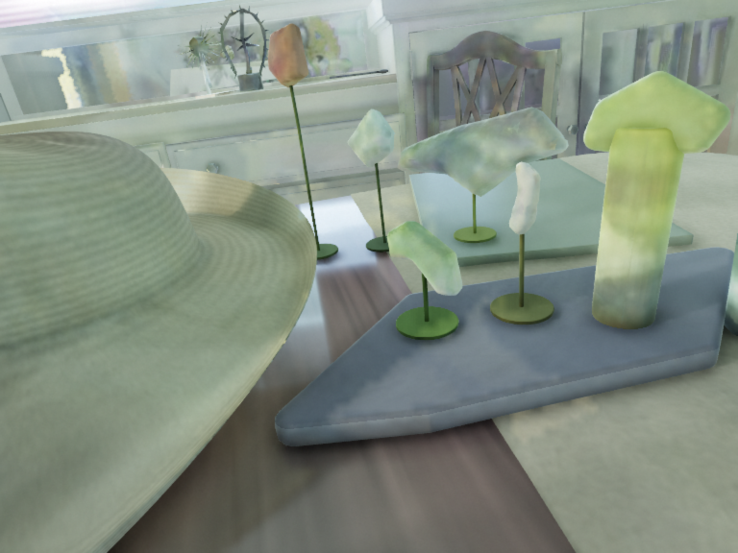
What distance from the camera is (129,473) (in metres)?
0.162

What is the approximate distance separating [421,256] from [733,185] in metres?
0.372

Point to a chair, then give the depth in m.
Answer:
(498, 48), 1.191 m

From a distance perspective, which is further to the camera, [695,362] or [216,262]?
[216,262]

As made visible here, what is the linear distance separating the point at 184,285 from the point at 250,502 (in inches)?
3.97

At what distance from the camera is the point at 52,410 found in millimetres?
168

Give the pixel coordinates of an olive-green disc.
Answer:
(508, 305)

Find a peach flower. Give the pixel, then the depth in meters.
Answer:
(288, 68), 0.331 meters

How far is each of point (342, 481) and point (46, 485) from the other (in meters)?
0.097

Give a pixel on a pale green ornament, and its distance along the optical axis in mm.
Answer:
(370,129), 348 mm

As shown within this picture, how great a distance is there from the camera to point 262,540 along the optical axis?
16.2 cm

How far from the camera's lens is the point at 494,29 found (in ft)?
4.417

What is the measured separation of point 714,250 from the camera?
0.294 m

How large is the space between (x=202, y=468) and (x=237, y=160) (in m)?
1.253

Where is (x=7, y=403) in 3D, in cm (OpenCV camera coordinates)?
(-12.3, 4.3, 16.6)

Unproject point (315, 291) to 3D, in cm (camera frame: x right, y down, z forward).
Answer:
(-3.7, 1.0, 33.5)

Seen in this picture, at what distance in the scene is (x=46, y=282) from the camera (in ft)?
0.584

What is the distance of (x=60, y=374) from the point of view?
0.175 m

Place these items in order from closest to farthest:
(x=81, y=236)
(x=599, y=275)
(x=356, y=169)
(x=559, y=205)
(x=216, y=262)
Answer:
(x=81, y=236) < (x=599, y=275) < (x=216, y=262) < (x=559, y=205) < (x=356, y=169)

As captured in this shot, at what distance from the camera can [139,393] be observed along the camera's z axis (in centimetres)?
17.9

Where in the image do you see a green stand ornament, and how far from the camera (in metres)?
(444, 322), 0.249 metres

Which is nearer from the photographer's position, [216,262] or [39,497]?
[39,497]
